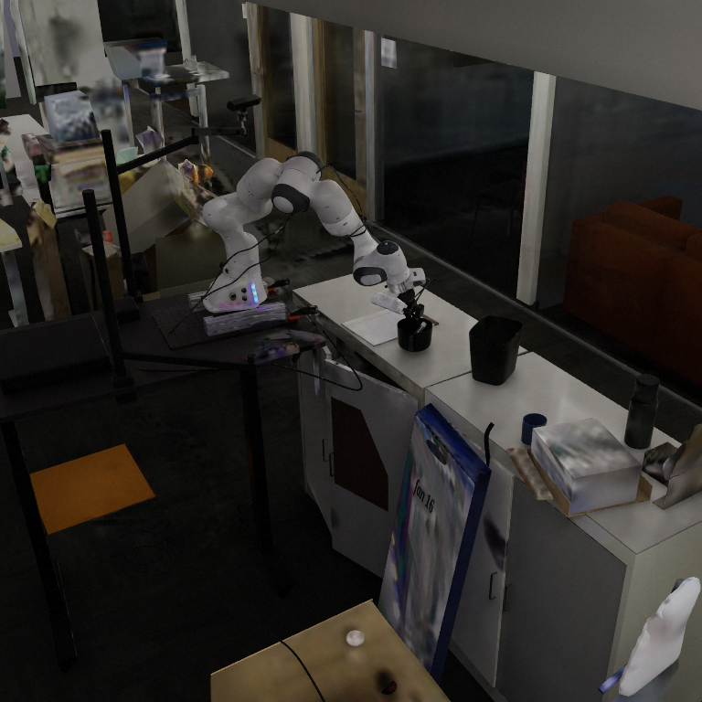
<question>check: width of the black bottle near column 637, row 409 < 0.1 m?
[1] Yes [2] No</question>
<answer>[1]</answer>
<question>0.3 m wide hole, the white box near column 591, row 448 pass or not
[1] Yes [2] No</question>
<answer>[1]</answer>
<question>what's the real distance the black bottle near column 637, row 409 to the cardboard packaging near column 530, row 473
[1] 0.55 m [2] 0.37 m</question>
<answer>[2]</answer>
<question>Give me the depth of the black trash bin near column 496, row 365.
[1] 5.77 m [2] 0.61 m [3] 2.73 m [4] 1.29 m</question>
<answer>[3]</answer>
